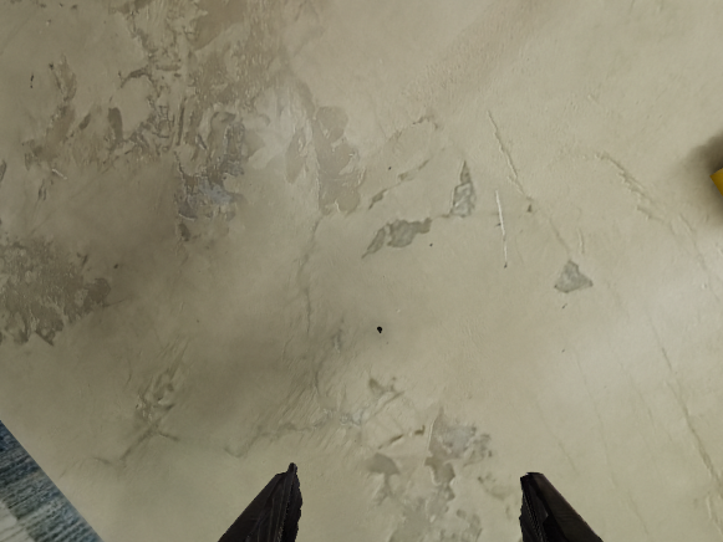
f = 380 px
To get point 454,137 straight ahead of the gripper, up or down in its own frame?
Up.

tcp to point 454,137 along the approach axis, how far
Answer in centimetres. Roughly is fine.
~15 cm.

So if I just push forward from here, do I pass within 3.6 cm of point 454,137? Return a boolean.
False

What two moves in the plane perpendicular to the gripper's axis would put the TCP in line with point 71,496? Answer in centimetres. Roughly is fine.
Left: 25 cm, down: 17 cm.

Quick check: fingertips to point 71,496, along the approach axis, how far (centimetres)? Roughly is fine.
~12 cm.

